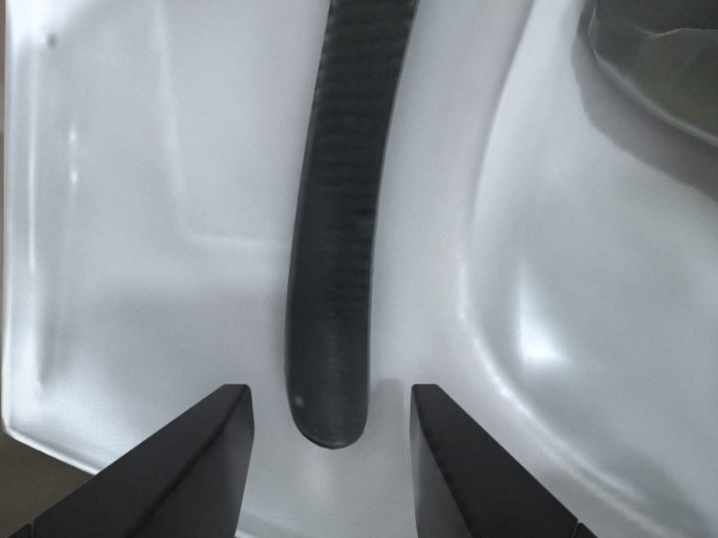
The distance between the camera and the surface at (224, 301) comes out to 10.3 centimetres.
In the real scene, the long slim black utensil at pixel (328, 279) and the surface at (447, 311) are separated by 2.3 centimetres, point to point.
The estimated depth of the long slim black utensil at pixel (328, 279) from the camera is 8.9 centimetres.
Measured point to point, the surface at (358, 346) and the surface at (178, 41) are 6.4 centimetres apart.
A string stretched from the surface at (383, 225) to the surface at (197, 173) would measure 3.8 centimetres.
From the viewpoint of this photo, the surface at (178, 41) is 9.1 centimetres away.
